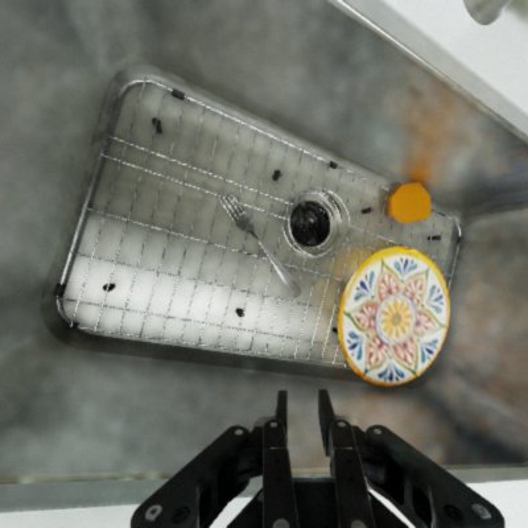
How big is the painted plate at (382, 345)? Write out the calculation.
True size ≈ 26.8 cm
Edge pixels: (393, 247), (393, 385)
Apparent size = 385 - 247 = 138 px
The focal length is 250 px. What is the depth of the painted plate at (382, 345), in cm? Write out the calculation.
Distance from the camera = focal length × true size / apparent size = 250 × 26.8 / 138 = 48.6 cm
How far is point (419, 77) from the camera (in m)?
0.28
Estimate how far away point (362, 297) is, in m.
0.47
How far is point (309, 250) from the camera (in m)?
0.48
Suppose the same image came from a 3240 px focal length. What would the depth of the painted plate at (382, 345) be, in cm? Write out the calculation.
Distance from the camera = focal length × true size / apparent size = 3240 × 26.8 / 138 = 629.2 cm
